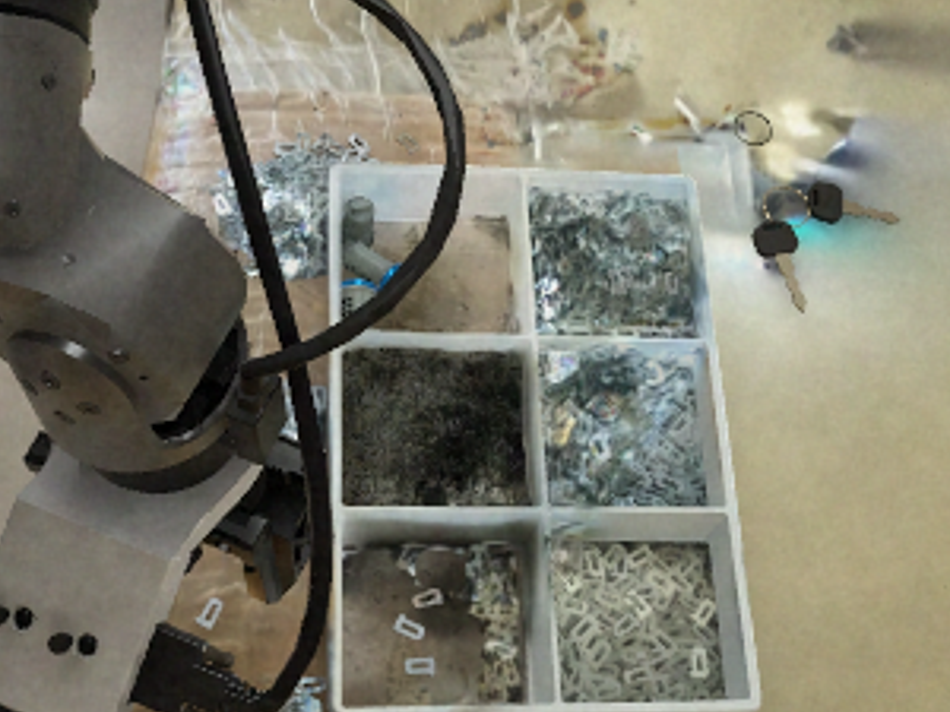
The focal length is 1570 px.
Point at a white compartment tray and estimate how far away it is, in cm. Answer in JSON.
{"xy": [489, 308], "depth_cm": 69.7}
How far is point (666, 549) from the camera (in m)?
0.642
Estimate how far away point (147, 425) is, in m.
0.401
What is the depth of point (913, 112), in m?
0.796
